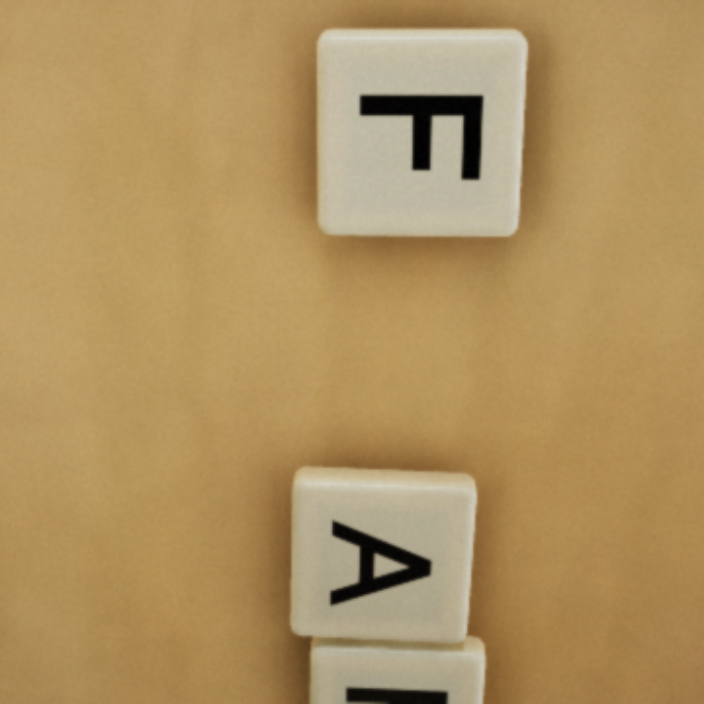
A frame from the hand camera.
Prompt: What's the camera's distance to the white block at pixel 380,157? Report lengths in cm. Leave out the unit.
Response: 11.8

